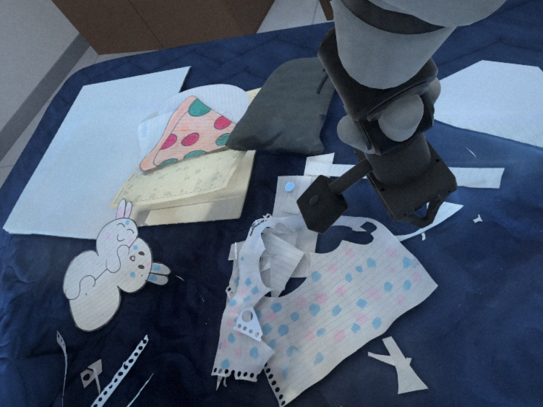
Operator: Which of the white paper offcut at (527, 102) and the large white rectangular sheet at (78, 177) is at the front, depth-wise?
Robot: The white paper offcut.
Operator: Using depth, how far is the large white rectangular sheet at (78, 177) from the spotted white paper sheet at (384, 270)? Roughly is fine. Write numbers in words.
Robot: Fifty-eight centimetres.
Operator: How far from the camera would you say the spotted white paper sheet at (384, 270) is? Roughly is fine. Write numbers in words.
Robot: Fifty-five centimetres.
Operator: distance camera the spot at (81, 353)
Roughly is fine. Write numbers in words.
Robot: Sixty-nine centimetres.
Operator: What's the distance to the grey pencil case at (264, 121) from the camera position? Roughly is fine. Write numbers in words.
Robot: Seventy-one centimetres.
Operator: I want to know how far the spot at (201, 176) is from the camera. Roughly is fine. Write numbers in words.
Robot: Seventy-three centimetres.
